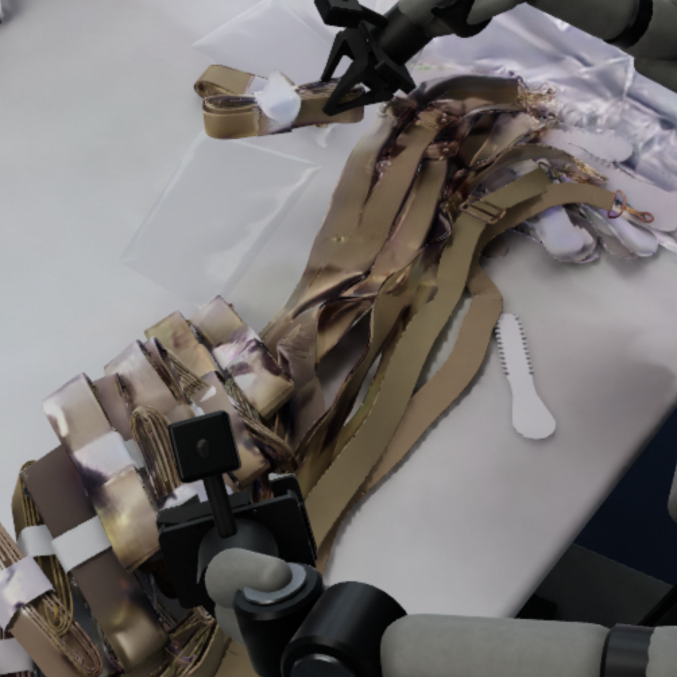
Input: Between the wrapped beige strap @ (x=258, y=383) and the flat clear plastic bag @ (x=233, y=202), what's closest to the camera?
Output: wrapped beige strap
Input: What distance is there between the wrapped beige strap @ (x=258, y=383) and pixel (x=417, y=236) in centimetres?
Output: 33.1
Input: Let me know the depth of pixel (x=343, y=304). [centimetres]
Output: 113.7
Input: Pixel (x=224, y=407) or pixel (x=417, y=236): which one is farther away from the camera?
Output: pixel (x=417, y=236)
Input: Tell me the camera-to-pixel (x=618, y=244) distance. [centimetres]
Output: 129.8
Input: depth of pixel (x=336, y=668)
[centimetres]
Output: 54.0
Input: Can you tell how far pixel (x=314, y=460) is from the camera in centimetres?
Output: 101.5
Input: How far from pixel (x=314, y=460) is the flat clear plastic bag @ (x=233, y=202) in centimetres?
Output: 40.4
